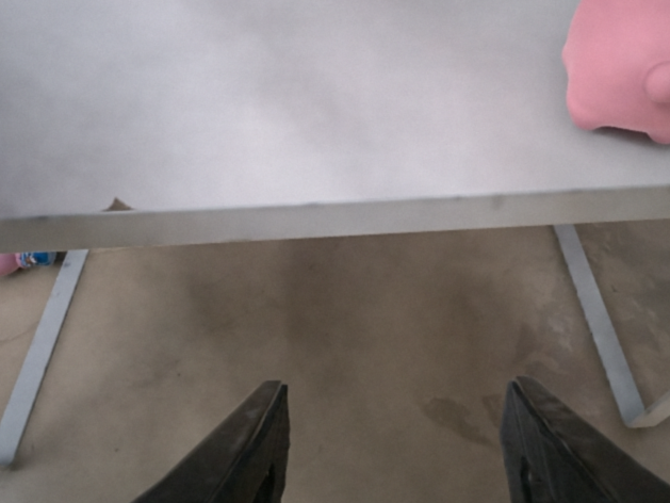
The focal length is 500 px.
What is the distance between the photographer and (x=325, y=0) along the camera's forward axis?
5.70 inches

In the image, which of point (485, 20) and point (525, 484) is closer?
point (525, 484)

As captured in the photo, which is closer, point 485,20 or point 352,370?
point 485,20

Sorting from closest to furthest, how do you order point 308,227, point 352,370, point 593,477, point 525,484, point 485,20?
point 593,477 → point 525,484 → point 308,227 → point 485,20 → point 352,370

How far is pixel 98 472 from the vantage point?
233 millimetres

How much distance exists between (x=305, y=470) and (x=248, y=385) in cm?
4.8

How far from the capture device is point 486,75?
119 mm

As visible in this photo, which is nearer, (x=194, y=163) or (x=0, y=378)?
(x=194, y=163)

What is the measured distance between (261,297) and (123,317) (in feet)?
0.236

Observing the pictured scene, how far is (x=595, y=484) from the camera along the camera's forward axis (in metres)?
0.055

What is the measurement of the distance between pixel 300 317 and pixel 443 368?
78 mm

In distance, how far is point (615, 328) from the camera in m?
0.251

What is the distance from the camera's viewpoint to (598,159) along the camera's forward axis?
10.0 cm

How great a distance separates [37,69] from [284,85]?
0.207ft

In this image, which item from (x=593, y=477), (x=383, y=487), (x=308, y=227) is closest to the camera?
(x=593, y=477)

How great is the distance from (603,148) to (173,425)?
0.710ft

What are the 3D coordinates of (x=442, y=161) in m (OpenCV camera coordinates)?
(0.023, -0.019, 0.102)

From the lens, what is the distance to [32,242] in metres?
0.107

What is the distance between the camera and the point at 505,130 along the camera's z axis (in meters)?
0.107

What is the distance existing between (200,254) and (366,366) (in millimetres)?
118

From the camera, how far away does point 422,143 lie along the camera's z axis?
106 mm

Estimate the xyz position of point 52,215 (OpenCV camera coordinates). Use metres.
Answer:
(-0.053, -0.007, 0.101)

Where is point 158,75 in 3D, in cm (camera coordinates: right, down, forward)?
(-4.3, -4.4, 12.6)
